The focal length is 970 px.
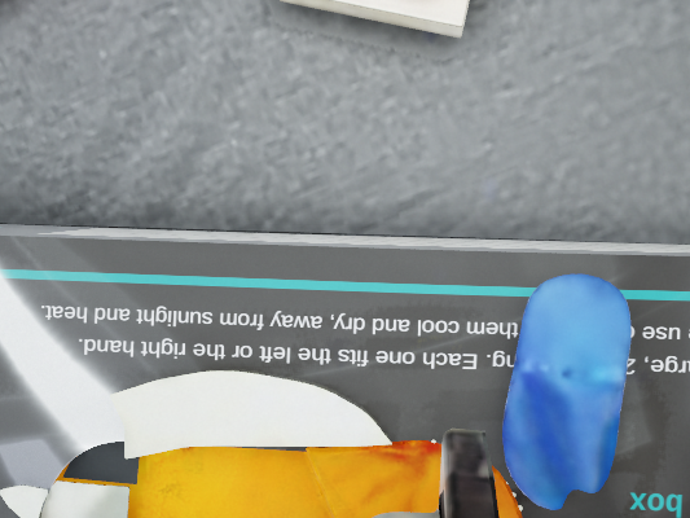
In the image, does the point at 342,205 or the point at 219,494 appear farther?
the point at 342,205

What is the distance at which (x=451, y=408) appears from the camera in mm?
208

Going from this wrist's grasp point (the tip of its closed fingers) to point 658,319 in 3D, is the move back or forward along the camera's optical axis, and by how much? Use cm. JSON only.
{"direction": "forward", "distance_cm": 4.0}

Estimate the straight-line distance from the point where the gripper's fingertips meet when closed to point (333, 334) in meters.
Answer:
0.069

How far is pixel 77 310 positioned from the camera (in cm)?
21.7

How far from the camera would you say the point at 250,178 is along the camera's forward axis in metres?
0.271

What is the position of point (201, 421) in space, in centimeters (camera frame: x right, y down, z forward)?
(-3.1, 3.5, 21.1)

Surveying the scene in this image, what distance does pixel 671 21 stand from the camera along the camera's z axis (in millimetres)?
256

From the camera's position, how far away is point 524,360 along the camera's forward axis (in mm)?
204

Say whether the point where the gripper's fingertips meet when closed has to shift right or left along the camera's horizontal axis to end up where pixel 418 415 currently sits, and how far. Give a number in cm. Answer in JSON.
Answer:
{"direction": "left", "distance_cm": 2.6}

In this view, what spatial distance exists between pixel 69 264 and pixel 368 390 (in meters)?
0.072

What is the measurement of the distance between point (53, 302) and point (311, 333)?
58mm

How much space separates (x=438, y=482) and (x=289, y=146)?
106 millimetres

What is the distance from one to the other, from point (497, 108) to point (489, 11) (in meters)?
0.026

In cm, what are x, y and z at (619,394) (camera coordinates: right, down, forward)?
(5.8, 2.9, 20.3)

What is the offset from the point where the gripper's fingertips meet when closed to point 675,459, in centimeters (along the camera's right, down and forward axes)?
(2.8, 0.3, 4.1)

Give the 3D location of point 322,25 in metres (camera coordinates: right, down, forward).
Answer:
(-0.006, -0.064, 0.266)

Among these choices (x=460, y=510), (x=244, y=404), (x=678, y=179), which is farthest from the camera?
(x=678, y=179)

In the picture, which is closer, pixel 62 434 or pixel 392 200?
pixel 62 434

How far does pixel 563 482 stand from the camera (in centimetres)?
20.6

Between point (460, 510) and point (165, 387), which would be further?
point (165, 387)

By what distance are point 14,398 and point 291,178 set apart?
9.4cm

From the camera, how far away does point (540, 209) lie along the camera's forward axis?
10.34 inches

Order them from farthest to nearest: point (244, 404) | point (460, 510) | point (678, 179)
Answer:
1. point (678, 179)
2. point (244, 404)
3. point (460, 510)

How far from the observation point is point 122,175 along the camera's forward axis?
0.900ft

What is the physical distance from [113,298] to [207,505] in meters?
0.050

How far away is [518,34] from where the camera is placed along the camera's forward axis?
0.856ft
